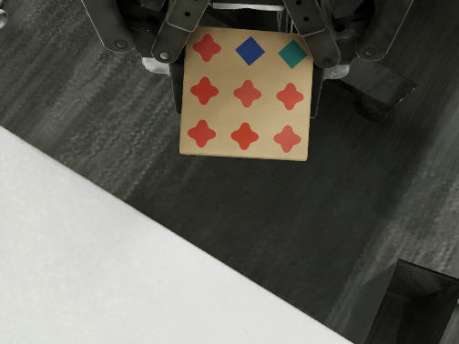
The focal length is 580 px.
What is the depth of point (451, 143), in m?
1.17
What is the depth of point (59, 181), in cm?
25.2
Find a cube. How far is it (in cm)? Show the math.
Position in the image: (265, 88)
Edges: (183, 89), (311, 97)
Size in the image = √((311 − 183)² + (97 − 89)²) = 128 px
Actual size ≈ 5.7 cm
Depth = focal length × actual size ÷ size in the image = 580 × 5.7 ÷ 128 = 25.8 cm
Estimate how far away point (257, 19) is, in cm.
105.3
